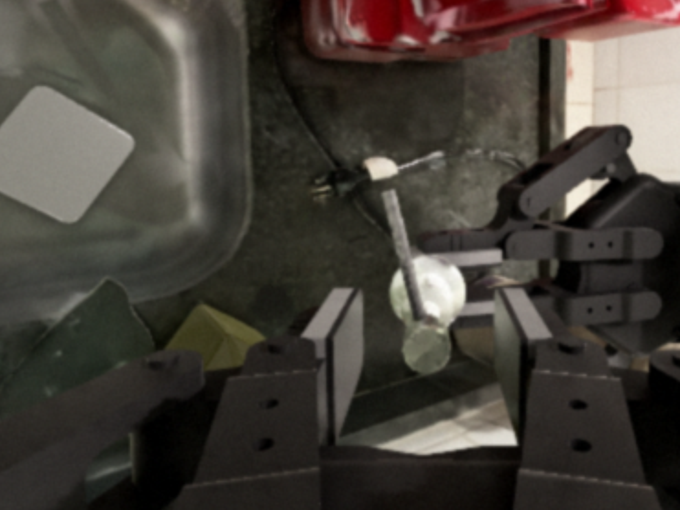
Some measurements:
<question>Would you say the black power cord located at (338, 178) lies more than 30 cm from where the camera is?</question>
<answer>Yes.</answer>
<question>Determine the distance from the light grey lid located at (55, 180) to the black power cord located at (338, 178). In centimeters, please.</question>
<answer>Measured in 3D, the distance from the light grey lid located at (55, 180) to the black power cord located at (338, 178) is 27.7 cm.</answer>
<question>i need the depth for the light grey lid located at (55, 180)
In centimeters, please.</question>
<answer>In camera coordinates, the light grey lid located at (55, 180) has a depth of 58.3 cm.</answer>
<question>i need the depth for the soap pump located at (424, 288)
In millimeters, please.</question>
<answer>The range from the camera to the soap pump located at (424, 288) is 180 mm.</answer>
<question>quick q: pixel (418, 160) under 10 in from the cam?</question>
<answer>No.</answer>
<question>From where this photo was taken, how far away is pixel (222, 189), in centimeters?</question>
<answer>Pixel (222, 189) has a depth from the camera of 59.9 cm.</answer>
